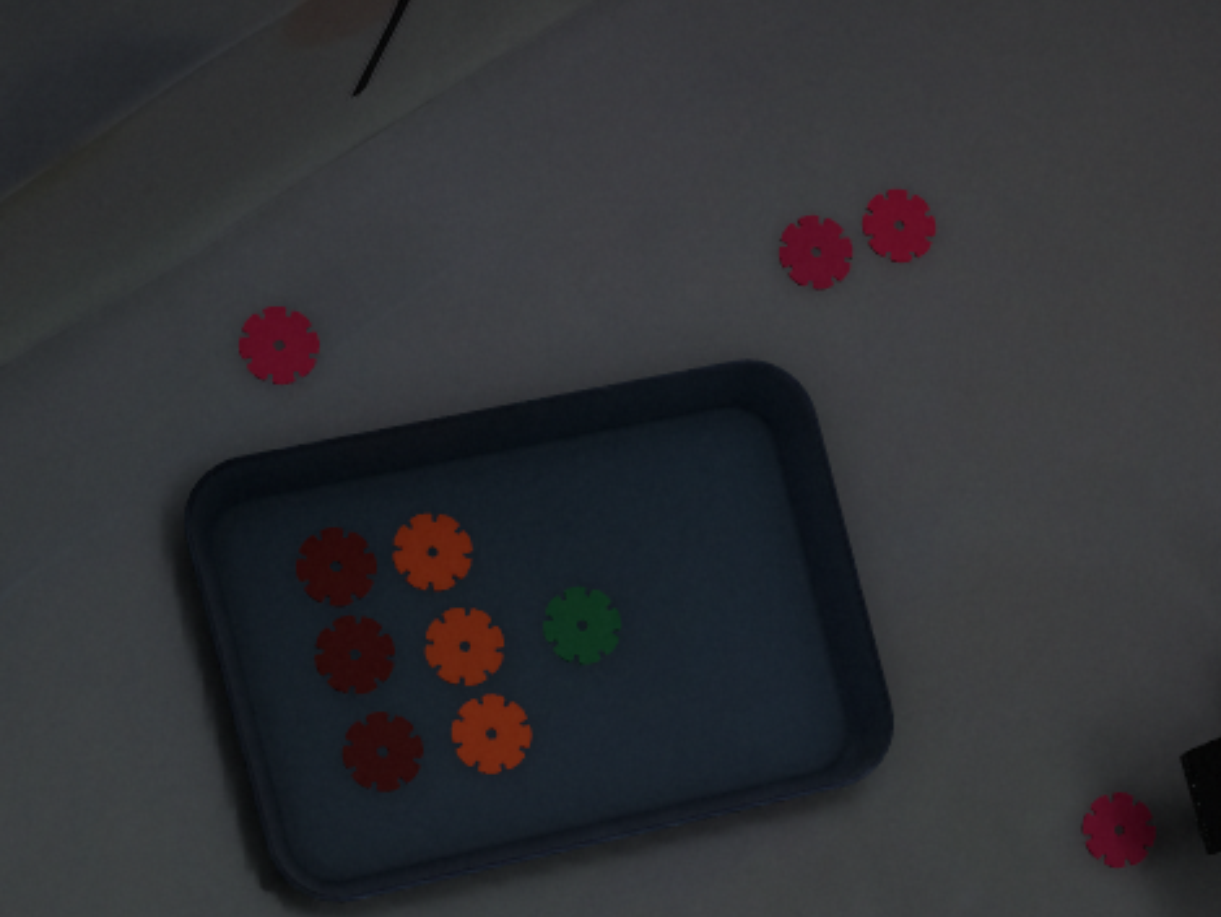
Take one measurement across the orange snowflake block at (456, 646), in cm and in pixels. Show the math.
Real size ~ 2.9 cm
Opposite edges: (426, 646), (496, 646)
Apparent size = 496 - 426 = 70 px
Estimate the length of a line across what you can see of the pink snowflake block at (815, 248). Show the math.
Real size ~ 3.4 cm
Opposite edges: (815, 215), (815, 290)
Apparent size = 290 - 215 = 75 px
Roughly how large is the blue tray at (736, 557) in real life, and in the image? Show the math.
Real size ~ 27.1 cm
Opposite edges: (226, 695), (851, 549)
Apparent size = sqrt((851 - 226)**2 + (695 - 549)**2) = 642 px
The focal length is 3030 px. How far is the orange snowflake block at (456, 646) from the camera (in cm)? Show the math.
Distance from the camera = focal length * real size / apparent size = 3030 * 2.9 / 70 = 125.5 cm
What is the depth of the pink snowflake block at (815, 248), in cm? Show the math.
Distance from the camera = focal length * real size / apparent size = 3030 * 3.4 / 75 = 137.4 cm
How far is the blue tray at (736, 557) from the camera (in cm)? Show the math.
Distance from the camera = focal length * real size / apparent size = 3030 * 27.1 / 642 = 127.9 cm
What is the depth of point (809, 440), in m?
1.297
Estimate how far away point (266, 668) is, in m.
1.259
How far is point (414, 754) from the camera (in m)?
1.267
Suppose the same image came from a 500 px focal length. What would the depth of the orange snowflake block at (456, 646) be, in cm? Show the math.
Distance from the camera = focal length * real size / apparent size = 500 * 2.9 / 70 = 20.7 cm
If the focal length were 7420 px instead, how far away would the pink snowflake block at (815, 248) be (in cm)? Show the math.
Distance from the camera = focal length * real size / apparent size = 7420 * 3.4 / 75 = 336.4 cm
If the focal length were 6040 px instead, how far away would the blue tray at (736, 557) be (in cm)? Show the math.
Distance from the camera = focal length * real size / apparent size = 6040 * 27.1 / 642 = 255.0 cm
